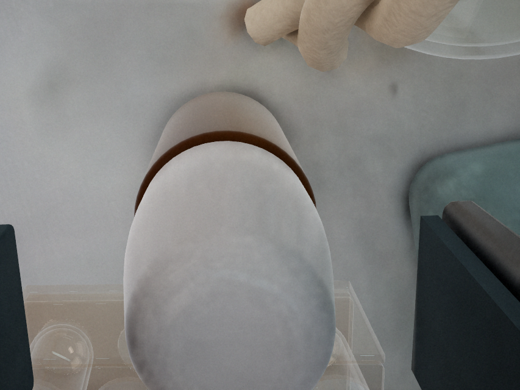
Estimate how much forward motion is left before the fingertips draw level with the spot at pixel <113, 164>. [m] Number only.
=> 0.096
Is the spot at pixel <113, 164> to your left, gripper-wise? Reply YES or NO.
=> YES
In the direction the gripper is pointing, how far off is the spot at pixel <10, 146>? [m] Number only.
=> 0.096
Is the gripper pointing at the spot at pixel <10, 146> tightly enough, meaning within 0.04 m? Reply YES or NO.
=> NO
